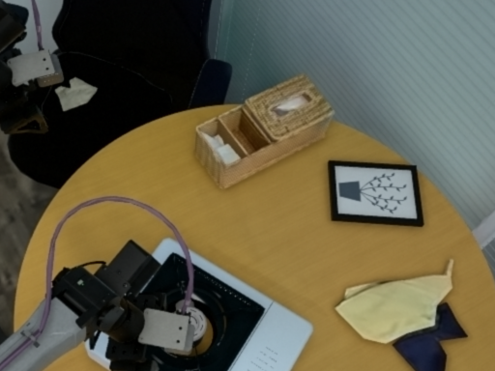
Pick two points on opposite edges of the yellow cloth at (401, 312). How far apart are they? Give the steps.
Actual span ≈ 11.6 cm
Endpoints: (392, 280), (407, 333)
Span in the image = sqrt((407 - 392)^2 + (333 - 280)^2) = 55 px
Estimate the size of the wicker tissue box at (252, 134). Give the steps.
Actual span ≈ 32.1 cm
Endpoints: (200, 162), (324, 98)
Span in the image = sqrt((324 - 200)^2 + (162 - 98)^2) = 140 px
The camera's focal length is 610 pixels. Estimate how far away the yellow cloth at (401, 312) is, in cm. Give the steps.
Distance from the camera = focal length * actual span / span in the image = 610 * 11.6 / 55 = 128.7 cm
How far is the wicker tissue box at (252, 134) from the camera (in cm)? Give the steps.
Distance from the camera = focal length * actual span / span in the image = 610 * 32.1 / 140 = 139.9 cm
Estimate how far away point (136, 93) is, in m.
1.79
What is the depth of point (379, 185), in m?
1.40
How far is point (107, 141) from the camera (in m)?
1.78
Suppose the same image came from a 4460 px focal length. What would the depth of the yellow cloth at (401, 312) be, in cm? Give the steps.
Distance from the camera = focal length * actual span / span in the image = 4460 * 11.6 / 55 = 940.7 cm
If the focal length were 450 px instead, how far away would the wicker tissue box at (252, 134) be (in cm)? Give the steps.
Distance from the camera = focal length * actual span / span in the image = 450 * 32.1 / 140 = 103.2 cm
